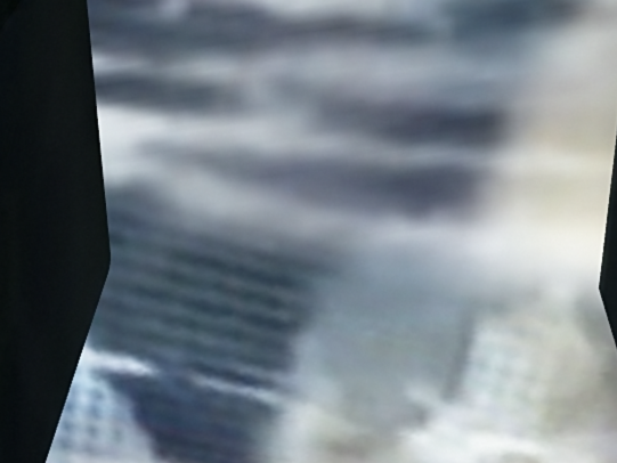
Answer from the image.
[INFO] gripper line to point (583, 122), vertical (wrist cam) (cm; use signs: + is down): +2.4
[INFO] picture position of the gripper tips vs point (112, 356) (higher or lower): higher
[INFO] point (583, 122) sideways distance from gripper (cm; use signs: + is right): +2.2
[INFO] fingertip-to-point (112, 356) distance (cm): 7.5
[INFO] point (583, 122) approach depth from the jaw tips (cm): 4.6
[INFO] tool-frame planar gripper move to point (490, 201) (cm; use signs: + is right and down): [+1.3, +3.3]
